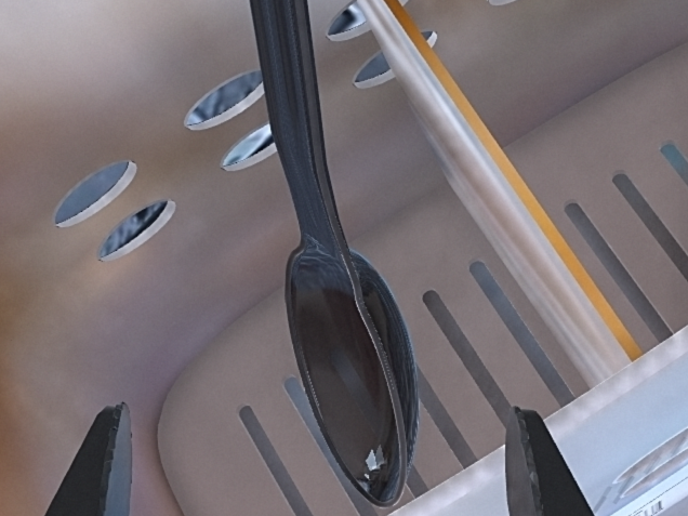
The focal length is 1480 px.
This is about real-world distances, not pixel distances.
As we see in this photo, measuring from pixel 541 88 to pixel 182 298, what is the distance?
7.4cm

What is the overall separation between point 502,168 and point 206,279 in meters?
0.11

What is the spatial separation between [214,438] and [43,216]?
0.227 feet

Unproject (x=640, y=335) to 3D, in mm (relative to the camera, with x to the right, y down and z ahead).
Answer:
(51, 13, 257)

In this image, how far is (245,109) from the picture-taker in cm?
22.5

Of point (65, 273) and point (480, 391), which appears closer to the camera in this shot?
point (65, 273)

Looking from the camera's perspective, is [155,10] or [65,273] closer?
[155,10]

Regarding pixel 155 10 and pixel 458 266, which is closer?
pixel 155 10

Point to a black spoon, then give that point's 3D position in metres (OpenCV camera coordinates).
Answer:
[367, 399], at (0.004, 0.025, 0.258)

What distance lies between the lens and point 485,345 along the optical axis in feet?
0.87

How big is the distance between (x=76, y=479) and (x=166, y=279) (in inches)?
6.30

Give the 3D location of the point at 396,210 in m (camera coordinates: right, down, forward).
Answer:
(0.010, -0.009, 0.276)

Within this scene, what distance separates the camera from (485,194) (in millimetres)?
205

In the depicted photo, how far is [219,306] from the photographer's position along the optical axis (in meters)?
0.27

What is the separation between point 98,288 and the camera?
9.49 inches

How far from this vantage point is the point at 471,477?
146 millimetres

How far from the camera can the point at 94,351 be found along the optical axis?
0.25m

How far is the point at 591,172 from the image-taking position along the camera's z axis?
0.885 feet
